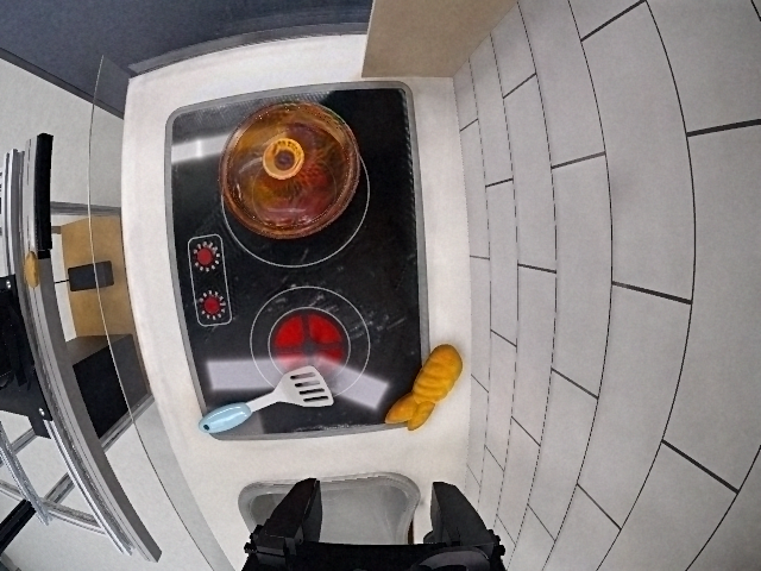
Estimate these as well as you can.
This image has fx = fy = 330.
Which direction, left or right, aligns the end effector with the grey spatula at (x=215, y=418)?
left
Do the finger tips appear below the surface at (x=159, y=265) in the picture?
yes
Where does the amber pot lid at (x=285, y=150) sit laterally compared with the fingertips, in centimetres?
5.1cm left
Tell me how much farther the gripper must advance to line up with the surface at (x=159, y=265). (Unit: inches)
about 3.1in
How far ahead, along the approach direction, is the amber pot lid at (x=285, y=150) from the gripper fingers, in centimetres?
about 2.8cm
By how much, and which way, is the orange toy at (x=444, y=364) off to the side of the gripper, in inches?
2.0in right
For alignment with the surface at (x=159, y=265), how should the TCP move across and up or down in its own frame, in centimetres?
17.1cm left / 12.1cm up
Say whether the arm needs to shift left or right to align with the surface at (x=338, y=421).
left
